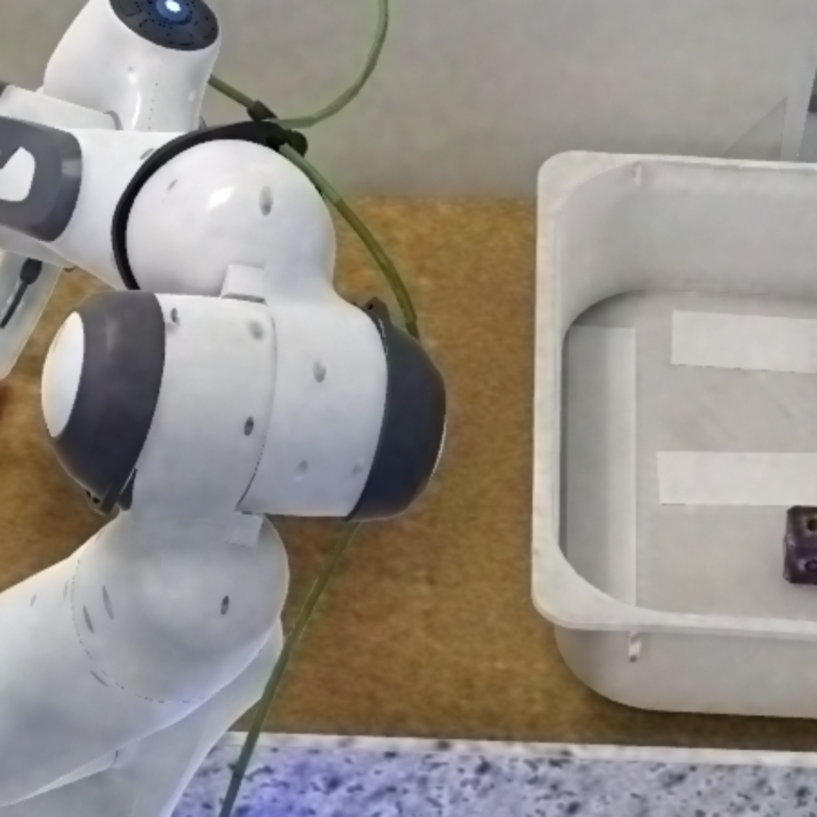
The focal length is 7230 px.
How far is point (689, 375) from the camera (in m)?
4.548
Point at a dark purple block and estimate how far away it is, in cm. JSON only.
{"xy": [814, 547], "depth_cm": 439.1}
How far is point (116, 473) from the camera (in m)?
3.832
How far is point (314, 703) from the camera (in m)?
4.344
